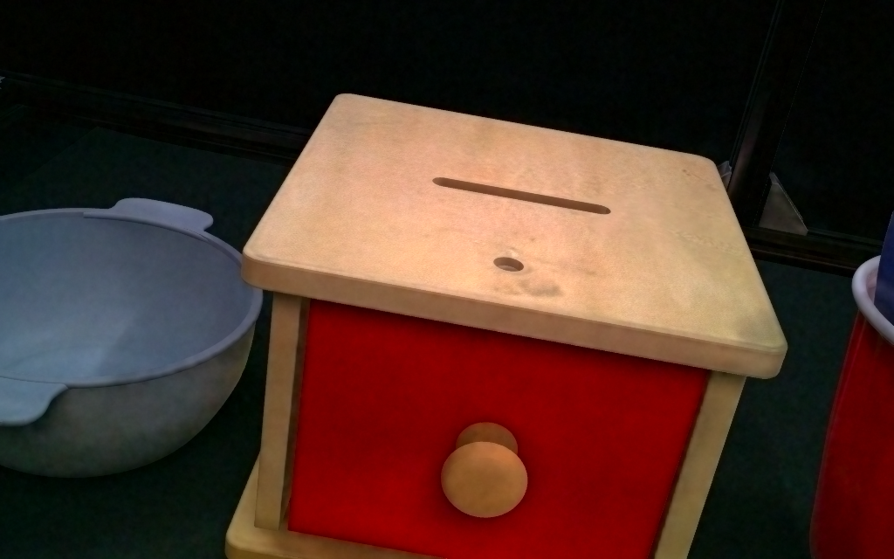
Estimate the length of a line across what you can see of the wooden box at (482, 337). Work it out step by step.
True size ≈ 14.1 cm
Edges: (270, 325), (785, 355)
Size in the image = √((785 − 270)² + (355 − 325)²) = 516 px
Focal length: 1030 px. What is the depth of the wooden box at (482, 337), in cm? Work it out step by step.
Depth = focal length × true size ÷ size in the image = 1030 × 14.1 ÷ 516 = 28.1 cm
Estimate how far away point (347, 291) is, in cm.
27.4
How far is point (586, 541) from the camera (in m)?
0.316
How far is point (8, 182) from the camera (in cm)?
53.6
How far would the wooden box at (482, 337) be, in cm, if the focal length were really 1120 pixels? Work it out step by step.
Depth = focal length × true size ÷ size in the image = 1120 × 14.1 ÷ 516 = 30.6 cm
